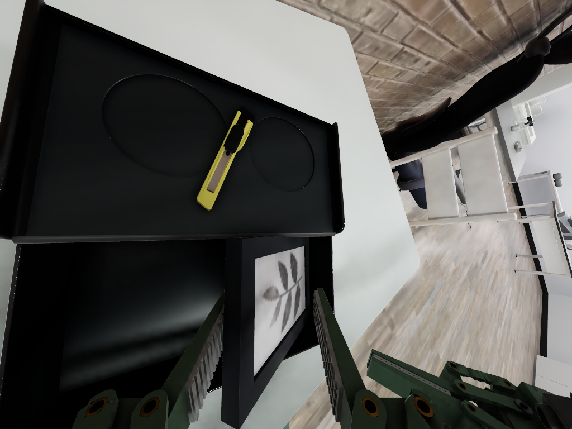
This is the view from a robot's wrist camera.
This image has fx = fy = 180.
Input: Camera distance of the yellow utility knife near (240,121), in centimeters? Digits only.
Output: 16.0
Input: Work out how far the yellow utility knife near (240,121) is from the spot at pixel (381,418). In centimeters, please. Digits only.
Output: 19.9
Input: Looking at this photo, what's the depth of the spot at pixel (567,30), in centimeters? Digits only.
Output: 67.0
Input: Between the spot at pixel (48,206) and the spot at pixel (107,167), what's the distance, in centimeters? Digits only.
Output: 3.5
